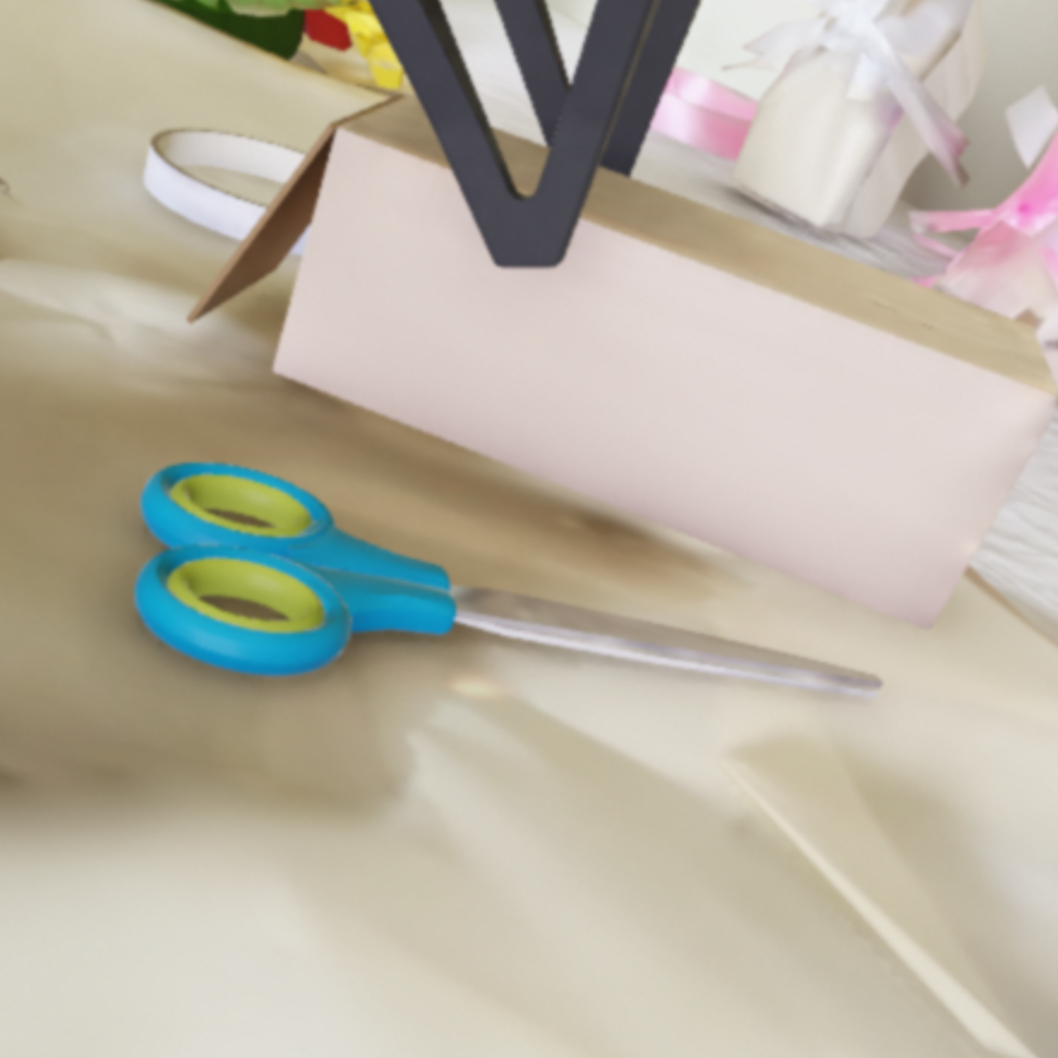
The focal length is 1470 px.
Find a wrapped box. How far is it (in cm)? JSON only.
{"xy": [831, 104], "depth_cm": 70.0}
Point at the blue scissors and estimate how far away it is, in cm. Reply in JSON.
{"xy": [310, 579], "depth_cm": 26.7}
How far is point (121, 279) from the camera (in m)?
0.391
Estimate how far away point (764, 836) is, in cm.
25.2
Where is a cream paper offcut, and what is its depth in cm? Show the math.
Pixel: (788, 824)
Opposite edges: (721, 760), (1015, 1057)
Span in the image = √((1015 - 721)² + (1057 - 760)²) = 418 px
Actual span ≈ 7.1 cm
Depth = focal length · actual span / span in the image = 1470 · 7.1 / 418 = 25.0 cm
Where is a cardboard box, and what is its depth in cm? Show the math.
Pixel: (840, 413)
Opposite edges: (273, 199), (1009, 490)
Span in the image = √((1009 - 273)² + (490 - 199)²) = 791 px
Actual span ≈ 18.9 cm
Depth = focal length · actual span / span in the image = 1470 · 18.9 / 791 = 35.1 cm
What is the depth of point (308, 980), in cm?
19.0
